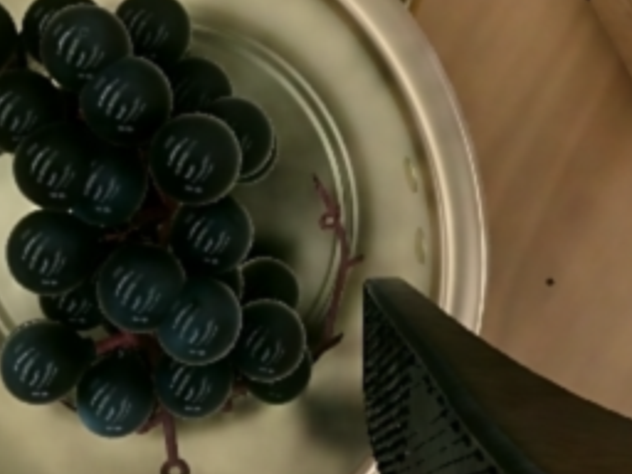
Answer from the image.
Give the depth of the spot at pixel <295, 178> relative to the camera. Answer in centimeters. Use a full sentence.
The camera sees the spot at pixel <295, 178> at a depth of 22.5 centimeters.
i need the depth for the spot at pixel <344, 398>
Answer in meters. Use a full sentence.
The spot at pixel <344, 398> has a depth from the camera of 0.198 meters.
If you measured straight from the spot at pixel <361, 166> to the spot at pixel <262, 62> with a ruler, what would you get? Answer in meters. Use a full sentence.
In the real scene, the spot at pixel <361, 166> and the spot at pixel <262, 62> are separated by 0.042 meters, point to point.
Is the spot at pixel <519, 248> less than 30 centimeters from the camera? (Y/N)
Y.
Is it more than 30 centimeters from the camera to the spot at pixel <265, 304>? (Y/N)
N.
